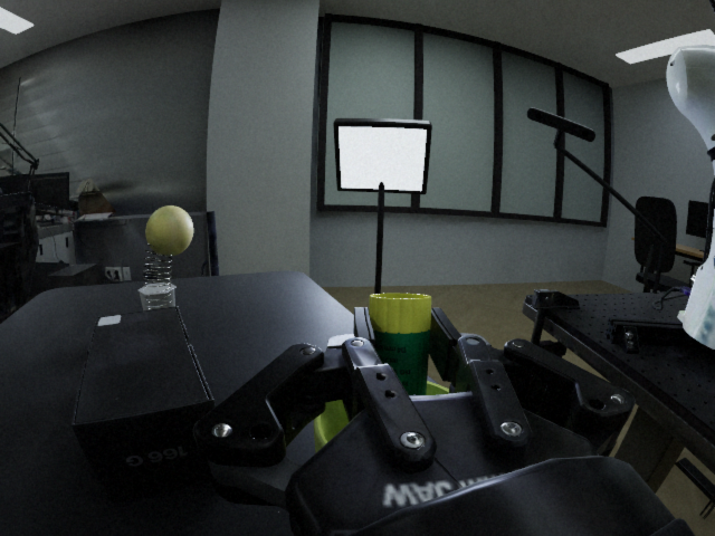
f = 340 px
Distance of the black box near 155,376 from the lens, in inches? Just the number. 8.2
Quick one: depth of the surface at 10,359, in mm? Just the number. 283
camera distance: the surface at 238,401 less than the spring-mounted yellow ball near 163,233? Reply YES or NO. YES
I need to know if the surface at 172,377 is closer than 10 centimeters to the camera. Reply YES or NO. NO
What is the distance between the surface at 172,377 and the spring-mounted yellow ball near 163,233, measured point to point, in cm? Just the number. 26.1
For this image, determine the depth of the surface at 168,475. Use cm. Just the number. 18.0
